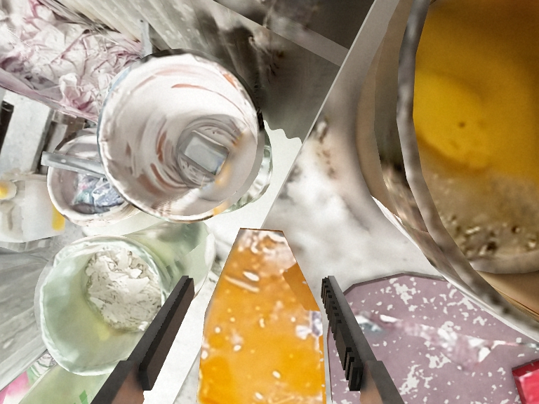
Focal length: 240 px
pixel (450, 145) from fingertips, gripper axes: 10.7 cm to the right / 7.8 cm up / 1.8 cm forward
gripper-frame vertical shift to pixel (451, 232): 3.1 cm up
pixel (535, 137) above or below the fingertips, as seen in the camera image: above
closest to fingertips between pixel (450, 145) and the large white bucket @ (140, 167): pixel (450, 145)
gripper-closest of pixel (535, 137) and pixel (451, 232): pixel (451, 232)
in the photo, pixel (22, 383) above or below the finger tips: below
